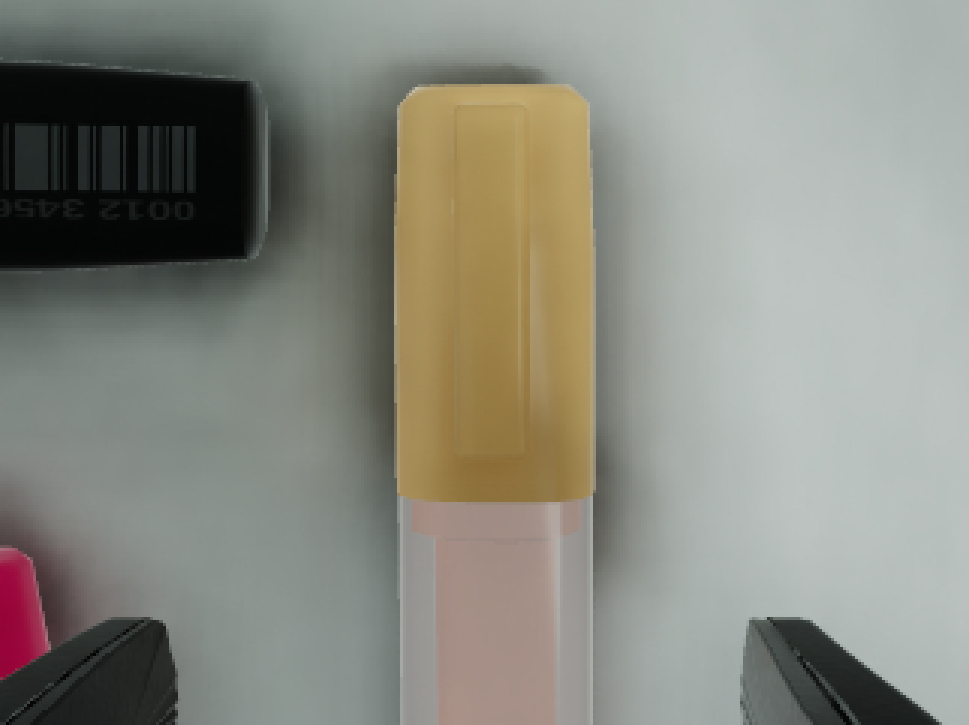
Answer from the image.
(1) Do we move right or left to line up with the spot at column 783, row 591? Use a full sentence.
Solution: To reach the spot at column 783, row 591, the hand has to go right.
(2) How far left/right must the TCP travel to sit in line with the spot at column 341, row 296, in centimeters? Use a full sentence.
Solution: To be in line with the spot at column 341, row 296, the fingertips should slide 1.6 centimeters left.
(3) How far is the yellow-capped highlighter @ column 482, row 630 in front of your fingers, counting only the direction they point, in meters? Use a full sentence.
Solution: The along-axis distance from the fingertips to the yellow-capped highlighter @ column 482, row 630 works out to 0.012 meters.
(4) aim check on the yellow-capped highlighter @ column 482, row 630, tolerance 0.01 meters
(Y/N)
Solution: N
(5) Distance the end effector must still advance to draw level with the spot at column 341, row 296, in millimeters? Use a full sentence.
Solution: The spot at column 341, row 296 lies ahead of the gripper tips, along the gripper axis, by 46 millimeters.
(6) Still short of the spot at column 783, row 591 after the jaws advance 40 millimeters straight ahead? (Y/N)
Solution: N
